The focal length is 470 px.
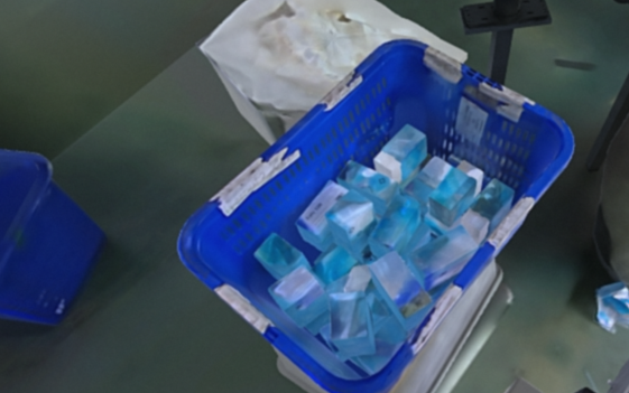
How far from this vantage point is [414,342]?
750 mm

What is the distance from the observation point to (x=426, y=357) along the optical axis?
121.2 centimetres

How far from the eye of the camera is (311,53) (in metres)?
1.714

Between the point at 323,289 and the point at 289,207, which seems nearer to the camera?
the point at 323,289

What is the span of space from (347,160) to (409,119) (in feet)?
0.712

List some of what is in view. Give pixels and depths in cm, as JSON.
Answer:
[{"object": "blue basket", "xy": [31, 259], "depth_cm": 163.1}]

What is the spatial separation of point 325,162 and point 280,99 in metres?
0.577

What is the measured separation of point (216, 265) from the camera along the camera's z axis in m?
0.997

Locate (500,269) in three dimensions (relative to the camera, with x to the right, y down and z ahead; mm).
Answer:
(641, 247, 1528)

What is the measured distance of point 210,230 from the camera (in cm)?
99.5

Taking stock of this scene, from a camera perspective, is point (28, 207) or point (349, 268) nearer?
point (349, 268)

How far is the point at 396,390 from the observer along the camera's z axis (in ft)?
3.647

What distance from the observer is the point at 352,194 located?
1.069 meters

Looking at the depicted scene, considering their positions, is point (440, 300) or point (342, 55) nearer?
point (440, 300)

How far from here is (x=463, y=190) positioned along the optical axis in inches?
42.71

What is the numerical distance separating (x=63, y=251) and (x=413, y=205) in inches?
48.51

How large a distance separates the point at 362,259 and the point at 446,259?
0.938 feet

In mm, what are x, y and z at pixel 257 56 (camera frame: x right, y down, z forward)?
(-174, -473, 1783)
